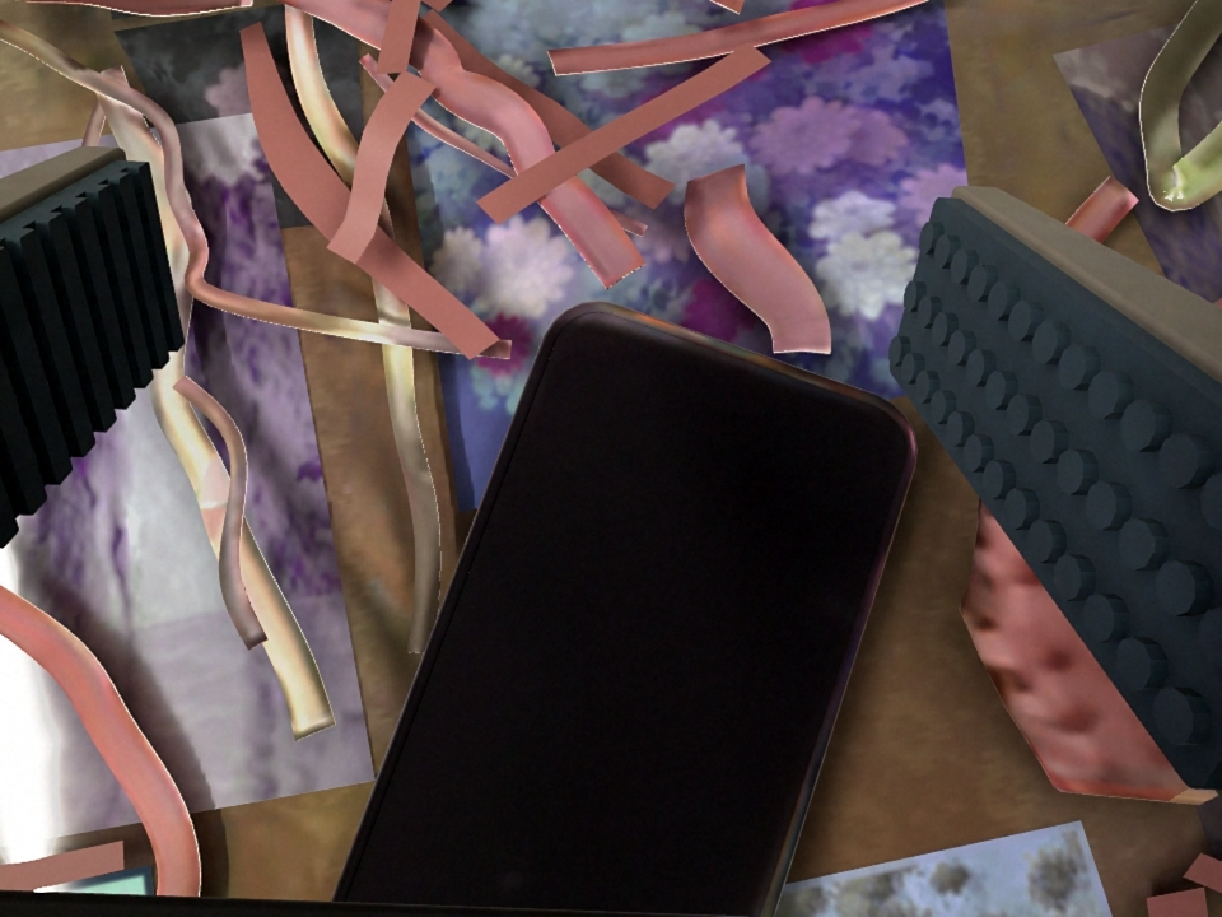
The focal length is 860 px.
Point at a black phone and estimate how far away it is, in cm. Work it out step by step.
Location: (649, 661)
Edge pixels: (447, 593), (833, 727)
Span in pixels = sqrt((833 - 447)^2 + (727 - 593)^2) = 409 px
True span ≈ 8.0 cm
Depth = focal length * true span / span in pixels = 860 * 8.0 / 409 = 16.8 cm
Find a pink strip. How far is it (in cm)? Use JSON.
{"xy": [83, 676], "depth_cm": 18.2}
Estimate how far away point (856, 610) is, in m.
0.170
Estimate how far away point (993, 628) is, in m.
0.169
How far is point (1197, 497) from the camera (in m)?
0.049
